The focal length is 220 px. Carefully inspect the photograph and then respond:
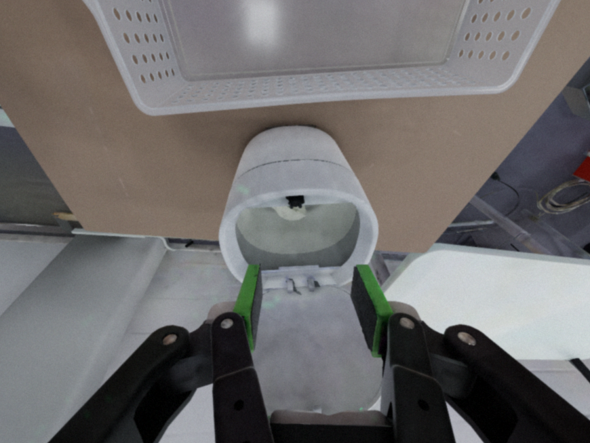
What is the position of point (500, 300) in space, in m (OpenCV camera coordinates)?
(0.527, 0.199, 0.572)

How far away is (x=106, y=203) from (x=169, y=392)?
13.14 inches

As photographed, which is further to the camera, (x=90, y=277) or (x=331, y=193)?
(x=90, y=277)

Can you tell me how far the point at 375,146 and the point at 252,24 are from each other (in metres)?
0.18

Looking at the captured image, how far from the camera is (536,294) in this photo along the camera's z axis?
560 millimetres

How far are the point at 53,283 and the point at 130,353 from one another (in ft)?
1.90

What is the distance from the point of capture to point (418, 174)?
0.30m

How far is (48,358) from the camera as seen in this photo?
93.1cm

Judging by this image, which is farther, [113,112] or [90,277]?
[90,277]

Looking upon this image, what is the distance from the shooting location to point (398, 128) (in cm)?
25.7

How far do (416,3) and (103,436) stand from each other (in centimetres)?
31.3

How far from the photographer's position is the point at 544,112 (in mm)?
1146

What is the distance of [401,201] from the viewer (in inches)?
13.12

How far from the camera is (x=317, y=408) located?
134 millimetres

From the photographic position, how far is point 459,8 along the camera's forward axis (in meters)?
0.19

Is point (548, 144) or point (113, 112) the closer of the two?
point (113, 112)

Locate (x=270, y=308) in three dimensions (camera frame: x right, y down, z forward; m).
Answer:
(-0.023, 0.080, 0.206)
